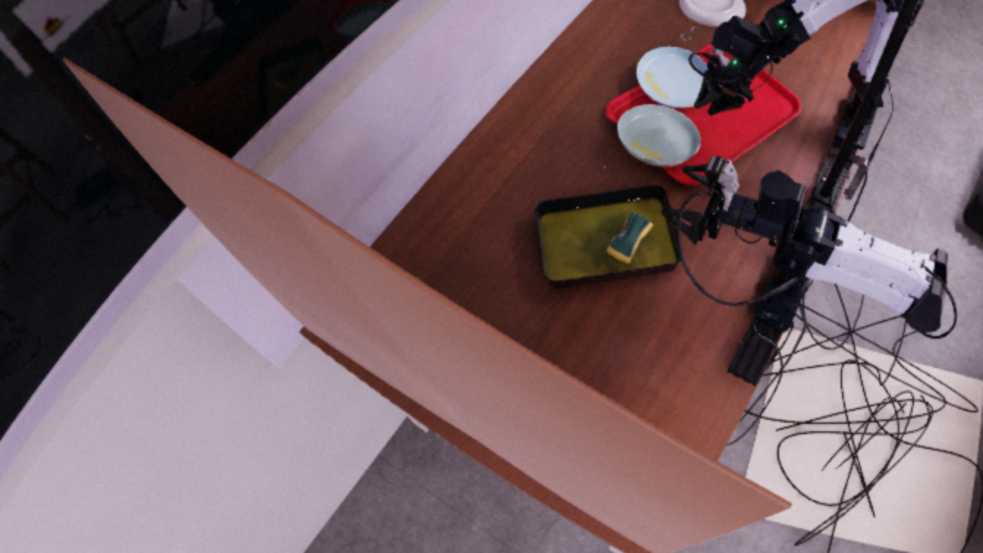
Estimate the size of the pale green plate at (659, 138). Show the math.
True size ≈ 17.9 cm
Edge pixels: (619, 135), (699, 135)
Size in the image = 699 − 619 = 80 px
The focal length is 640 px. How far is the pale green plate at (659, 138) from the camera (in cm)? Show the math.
Distance = focal length × true size / size in the image = 640 × 17.9 / 80 = 143.2 cm
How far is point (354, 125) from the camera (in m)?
1.100
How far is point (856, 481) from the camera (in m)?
1.590
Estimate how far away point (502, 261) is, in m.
1.261
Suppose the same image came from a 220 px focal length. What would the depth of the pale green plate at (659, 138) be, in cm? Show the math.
Distance = focal length × true size / size in the image = 220 × 17.9 / 80 = 49.2 cm
